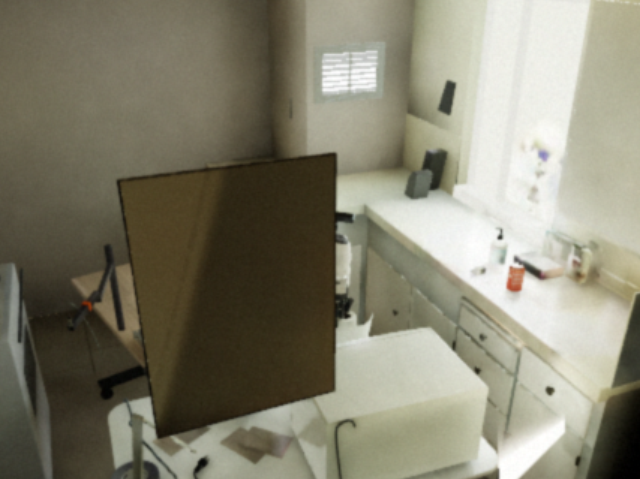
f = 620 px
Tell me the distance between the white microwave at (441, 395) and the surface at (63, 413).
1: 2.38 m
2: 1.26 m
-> 1: 2.38 m
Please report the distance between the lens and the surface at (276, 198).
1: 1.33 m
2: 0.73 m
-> 1: 1.33 m
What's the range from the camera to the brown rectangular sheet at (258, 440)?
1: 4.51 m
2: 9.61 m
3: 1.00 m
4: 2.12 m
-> 4: 2.12 m
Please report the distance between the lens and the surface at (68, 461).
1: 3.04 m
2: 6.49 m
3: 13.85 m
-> 1: 3.04 m
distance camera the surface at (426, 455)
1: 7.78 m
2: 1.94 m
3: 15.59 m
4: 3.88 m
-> 2: 1.94 m
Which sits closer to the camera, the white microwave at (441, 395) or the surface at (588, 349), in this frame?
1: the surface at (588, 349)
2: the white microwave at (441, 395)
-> 2: the white microwave at (441, 395)
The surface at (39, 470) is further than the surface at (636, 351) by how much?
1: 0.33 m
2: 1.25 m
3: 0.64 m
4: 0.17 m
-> 3: 0.64 m
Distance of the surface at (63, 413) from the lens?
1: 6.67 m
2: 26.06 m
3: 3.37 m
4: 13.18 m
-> 3: 3.37 m
